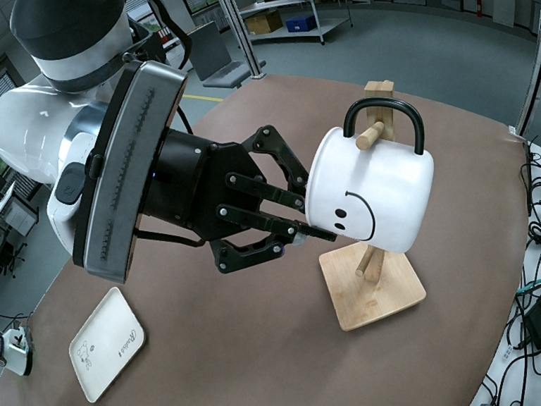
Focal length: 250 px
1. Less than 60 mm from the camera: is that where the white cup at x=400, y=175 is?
no
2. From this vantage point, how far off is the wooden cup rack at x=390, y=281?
384 mm
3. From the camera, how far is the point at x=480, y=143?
512 mm
